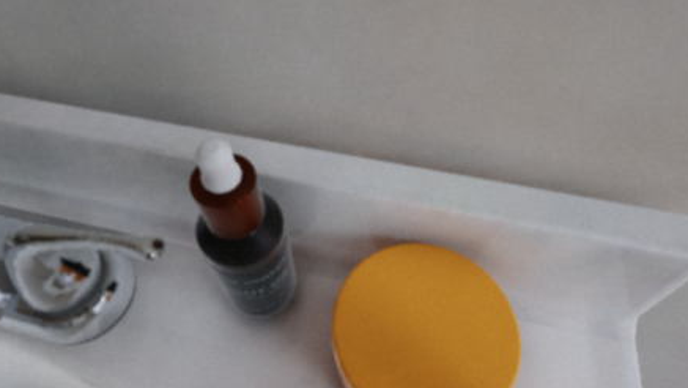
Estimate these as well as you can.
Q1. Give me the range from the camera to the dark dropper bottle near x=268, y=281. Measure in cm.
A1. roughly 18.1 cm

Q2. Give me the range from the camera to pixel x=381, y=377. Measure in cm.
A2. roughly 16.5 cm

Q3. Give me the range from the camera to pixel x=644, y=37. Measure in cm.
A3. roughly 13.4 cm

Q4. Give me the range from the camera to pixel x=81, y=67. Measure in cm.
A4. roughly 19.4 cm

Q5. Give me the range from the camera to pixel x=402, y=106. Measure in cm.
A5. roughly 17.5 cm

Q6. Give me the range from the camera to pixel x=52, y=350. Measure in cm.
A6. roughly 20.5 cm

Q7. Guess how far pixel x=32, y=382 is from the lens. Measure in cm.
A7. roughly 28.3 cm

